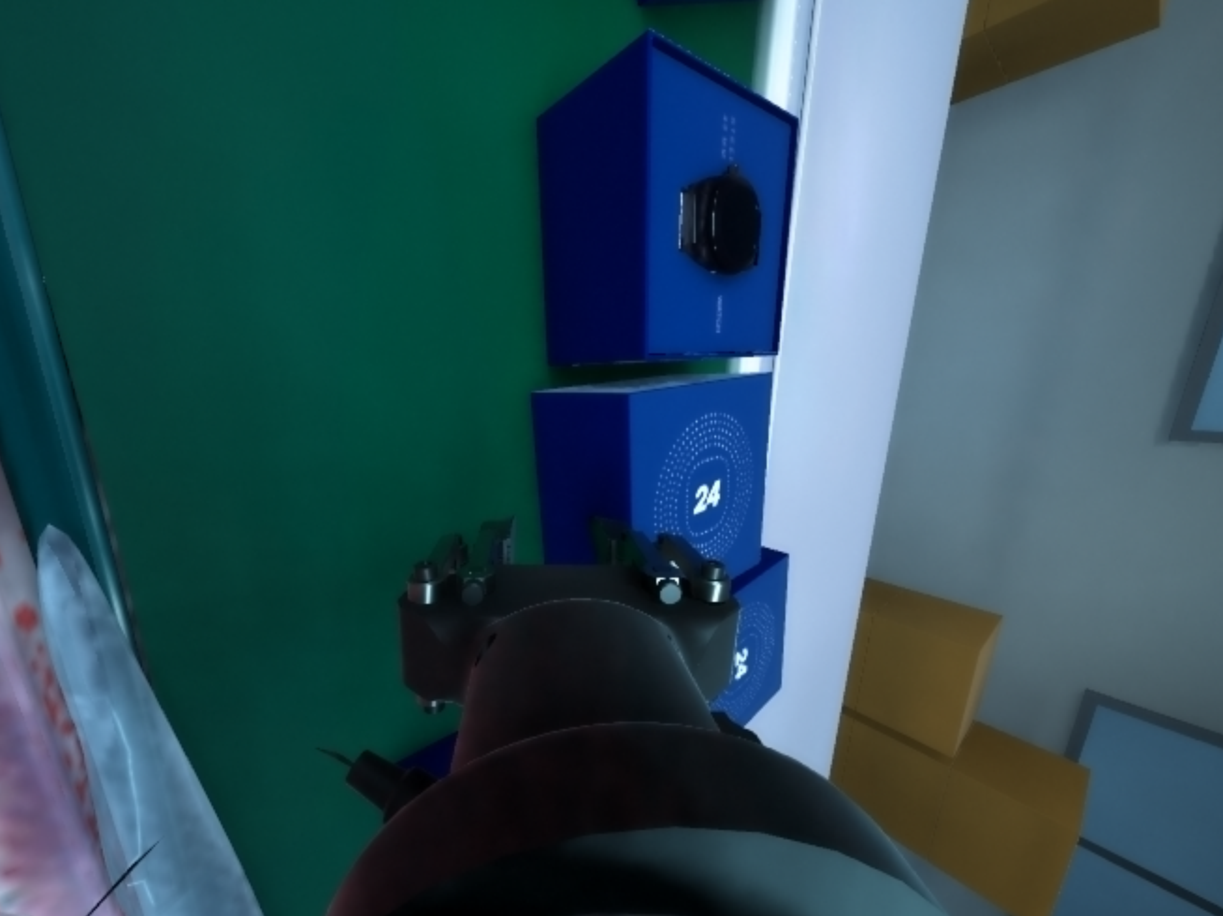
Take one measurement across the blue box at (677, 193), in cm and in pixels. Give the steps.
Actual size: about 14.2 cm
Edge pixels: (540, 200), (792, 189)
Apparent size = sqrt((792 - 540)^2 + (200 - 189)^2) = 252 px
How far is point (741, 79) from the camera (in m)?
0.315
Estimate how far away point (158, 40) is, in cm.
14.5
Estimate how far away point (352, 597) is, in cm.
21.8
